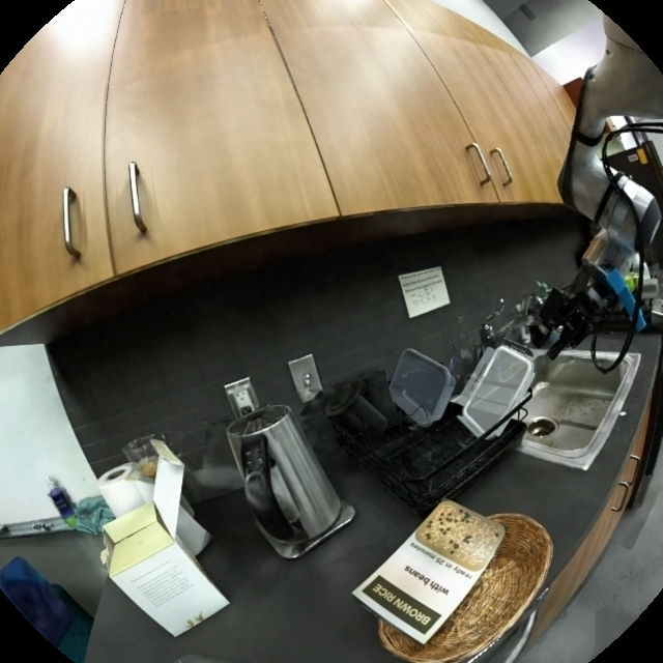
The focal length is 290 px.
Prompt: Does the gap between the lens and the container lid at (489, 403) exceed 10 in?
A) No
B) Yes
Response: B

Prompt: How far is the cabinet door at (178, 165) from the container lid at (489, 403)?
A) 27 in
B) 15 in
Response: A

Prompt: depth of the dark grey cylinder at (355, 404)
A) 55 in
B) 16 in
C) 24 in
D) 36 in
Response: C

Prompt: From the camera's point of view, how much farther is the point at (506, 195) than the point at (115, 230)?
A) 7 in
B) 12 in
Response: B

